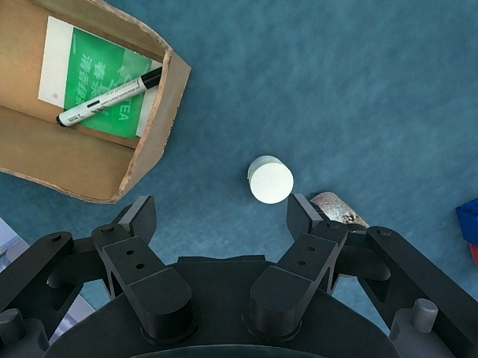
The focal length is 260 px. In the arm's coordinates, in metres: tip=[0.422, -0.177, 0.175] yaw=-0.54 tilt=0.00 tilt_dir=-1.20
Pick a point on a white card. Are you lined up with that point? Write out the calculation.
White card: at (57, 83)
Going straight down, the gripper lands at: (221, 145)
Error right in the picture ≈ -0.193 m
Error up in the picture ≈ 0.078 m
Picture right, in the arm's axes = (cos(yaw), sin(yaw)) = (cos(-0.54), sin(-0.54)) = (0.858, -0.514)
Picture up, in the arm's axes = (-sin(yaw), cos(yaw)) = (0.514, 0.858)
Move = error right × picture right + error up × picture up = -0.193 × (0.858, -0.514) + 0.078 × (0.514, 0.858) = (-0.126, 0.166) m
Target = tip + move = (0.422, -0.177) + (-0.126, 0.166) = (0.296, -0.011) m
Length of the move = √((-0.126)² + 0.166²) = 0.208 m
Lined up (within 0.02 m)? 0.208 ≥ 0.02, so no
